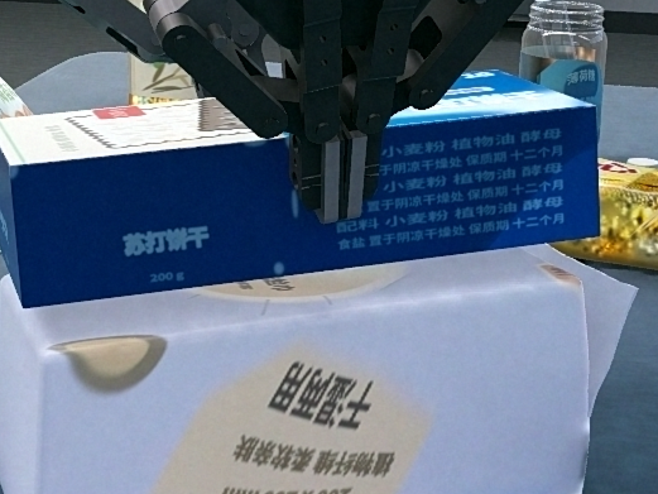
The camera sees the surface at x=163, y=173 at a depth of 61 cm.
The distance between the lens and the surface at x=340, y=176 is 60 cm.
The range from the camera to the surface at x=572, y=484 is 68 cm.
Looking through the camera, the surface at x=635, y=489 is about 73 cm away.
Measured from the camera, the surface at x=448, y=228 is 65 cm away.
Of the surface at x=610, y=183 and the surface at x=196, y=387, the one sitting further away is the surface at x=610, y=183.
